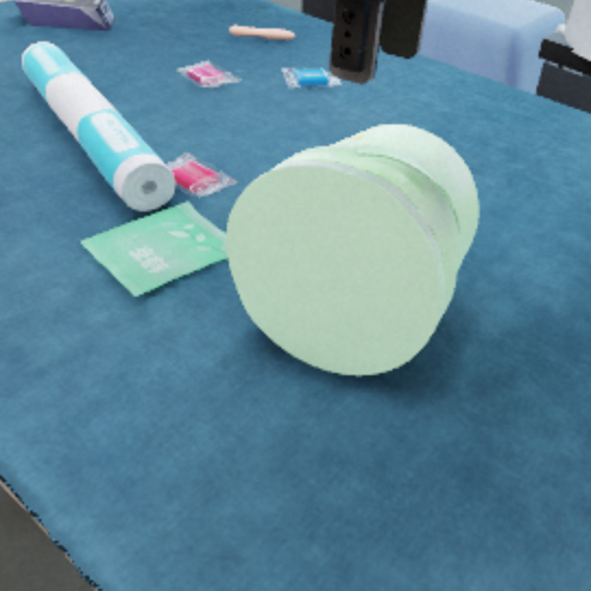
Question: From where the camera stands, is the spot at pixel (421, 306) or the green flat packet at (158, 254) closer?
Answer: The spot at pixel (421, 306)

Question: From where the camera stands, is the red wrapped block at (197, 182) or the light green bucket at (421, 155) closer?
Answer: The light green bucket

Question: From where the camera stands, is the spot at pixel (251, 291) or the spot at pixel (589, 90) closer?
Answer: The spot at pixel (251, 291)

Question: From where the camera stands, is the spot at pixel (371, 53) or the spot at pixel (162, 173) closer?
Answer: The spot at pixel (371, 53)

Question: From where the camera stands, is the spot at pixel (138, 240) or the spot at pixel (395, 293) closer?
Answer: The spot at pixel (395, 293)

Question: For the log: distance between the green flat packet at (158, 254) and the light green bucket at (421, 155)?
Answer: 223 mm

Question: What distance separates the red wrapped block at (197, 182) from the spot at pixel (589, 90)?
Answer: 579 mm

Question: What is the true 3D distance from the spot at pixel (138, 240) to the spot at pixel (395, 293)?
Answer: 244 mm

